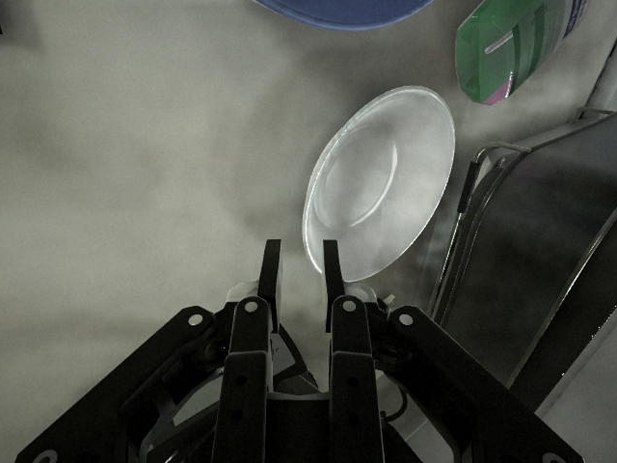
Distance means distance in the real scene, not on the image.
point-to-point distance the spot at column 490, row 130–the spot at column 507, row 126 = 0.034 metres
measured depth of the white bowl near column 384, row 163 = 0.245 metres
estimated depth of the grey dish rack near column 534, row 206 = 0.238 metres
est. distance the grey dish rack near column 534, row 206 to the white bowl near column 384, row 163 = 0.114 metres
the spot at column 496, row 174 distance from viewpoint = 0.272 metres
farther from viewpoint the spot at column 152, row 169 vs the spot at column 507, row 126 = the spot at column 507, row 126
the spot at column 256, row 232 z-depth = 0.207 metres
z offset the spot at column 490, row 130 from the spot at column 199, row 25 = 0.187 metres
